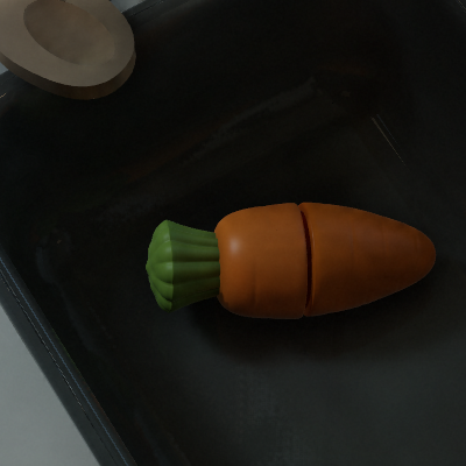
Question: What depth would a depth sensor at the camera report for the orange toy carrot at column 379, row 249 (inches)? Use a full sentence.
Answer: The estimated depth of the orange toy carrot at column 379, row 249 from the camera is 32.3 inches.

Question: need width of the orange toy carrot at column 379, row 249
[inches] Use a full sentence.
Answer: To fit around the orange toy carrot at column 379, row 249, the fingers should spread 1.2 inches.

